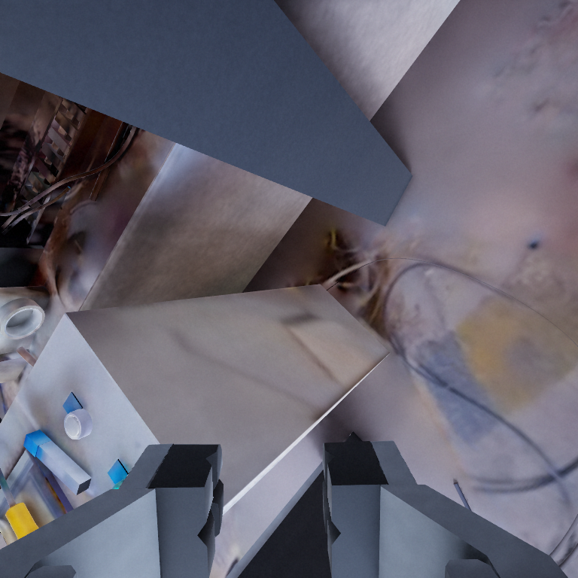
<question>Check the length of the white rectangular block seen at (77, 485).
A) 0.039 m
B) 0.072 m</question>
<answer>B</answer>
